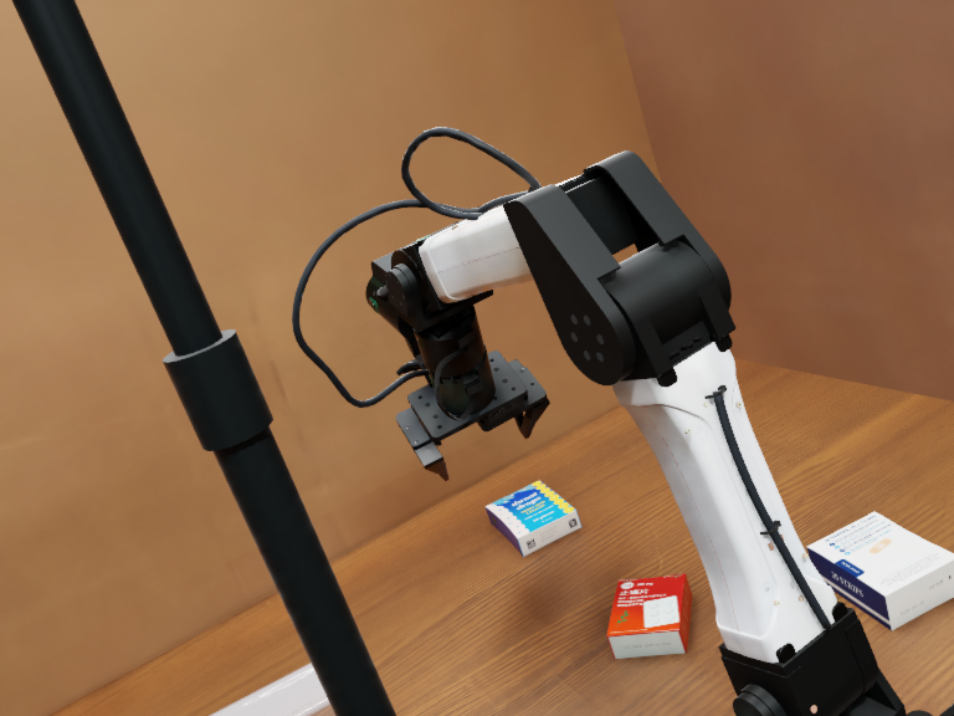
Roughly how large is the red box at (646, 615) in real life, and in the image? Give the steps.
True span ≈ 7.8 cm
Opposite edges: (610, 619), (690, 612)
Apparent span = √((690 - 610)² + (619 - 612)²) = 80 px
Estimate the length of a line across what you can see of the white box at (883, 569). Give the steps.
True span ≈ 9.5 cm
Opposite edges: (838, 594), (932, 543)
Apparent span = √((932 - 838)² + (594 - 543)²) = 107 px
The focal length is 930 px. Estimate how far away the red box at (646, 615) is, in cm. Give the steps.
Depth = focal length × true span / apparent span = 930 × 7.8 / 80 = 90.7 cm
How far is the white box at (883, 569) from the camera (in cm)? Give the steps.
Depth = focal length × true span / apparent span = 930 × 9.5 / 107 = 82.6 cm
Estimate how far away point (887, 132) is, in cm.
104.1
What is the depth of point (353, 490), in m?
1.257
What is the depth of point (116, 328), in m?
1.107
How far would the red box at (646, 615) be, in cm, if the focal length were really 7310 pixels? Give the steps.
Depth = focal length × true span / apparent span = 7310 × 7.8 / 80 = 712.7 cm
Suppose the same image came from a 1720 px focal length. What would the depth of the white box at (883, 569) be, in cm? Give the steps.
Depth = focal length × true span / apparent span = 1720 × 9.5 / 107 = 152.7 cm
